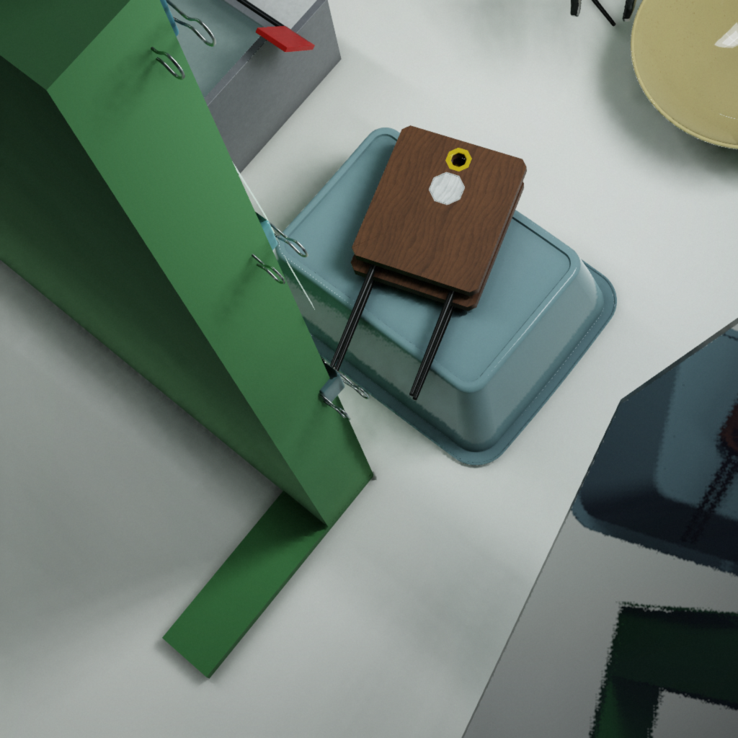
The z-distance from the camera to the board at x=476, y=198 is 125cm.
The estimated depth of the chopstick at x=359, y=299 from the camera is 124cm.
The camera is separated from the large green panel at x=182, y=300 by 79cm.
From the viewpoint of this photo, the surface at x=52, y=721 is 127cm away.
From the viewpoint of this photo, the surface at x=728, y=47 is 140cm away.
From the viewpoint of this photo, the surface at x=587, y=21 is 144cm away.
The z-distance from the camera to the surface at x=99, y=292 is 104cm.
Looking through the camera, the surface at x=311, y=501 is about 120cm away.
